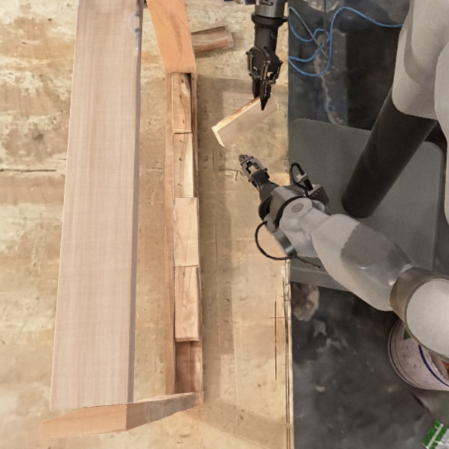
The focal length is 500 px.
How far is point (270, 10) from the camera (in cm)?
100.7
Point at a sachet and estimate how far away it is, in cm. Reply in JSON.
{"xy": [438, 447], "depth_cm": 179.6}
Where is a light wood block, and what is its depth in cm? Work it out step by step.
Location: (232, 126)
Edges: (216, 138), (274, 98)
Size in pixels = √((274 − 216)² + (138 − 98)²) = 70 px
True size ≈ 16.0 cm
Distance = focal length × true size / size in pixels = 500 × 16.0 / 70 = 114.3 cm
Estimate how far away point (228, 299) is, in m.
1.124
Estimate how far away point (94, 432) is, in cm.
45.1
